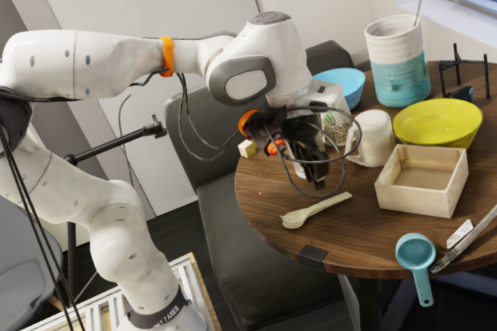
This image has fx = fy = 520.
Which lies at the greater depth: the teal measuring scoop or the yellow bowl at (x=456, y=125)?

The yellow bowl.

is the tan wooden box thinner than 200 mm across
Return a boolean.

True

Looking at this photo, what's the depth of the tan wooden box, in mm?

1034 mm.

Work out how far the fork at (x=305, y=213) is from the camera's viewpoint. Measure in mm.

1042 mm.

